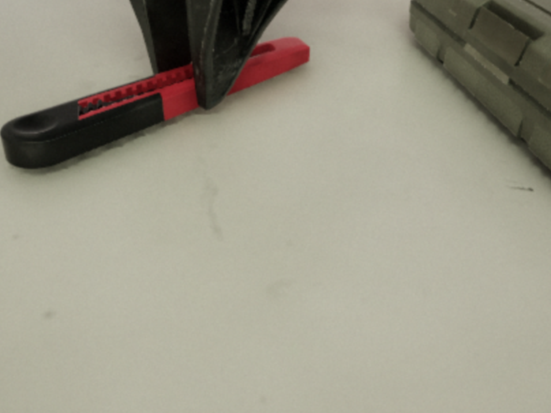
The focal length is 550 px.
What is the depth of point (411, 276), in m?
0.169
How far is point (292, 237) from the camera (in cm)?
17.9
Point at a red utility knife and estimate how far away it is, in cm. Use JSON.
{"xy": [82, 115], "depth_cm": 20.2}
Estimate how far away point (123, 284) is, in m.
0.155
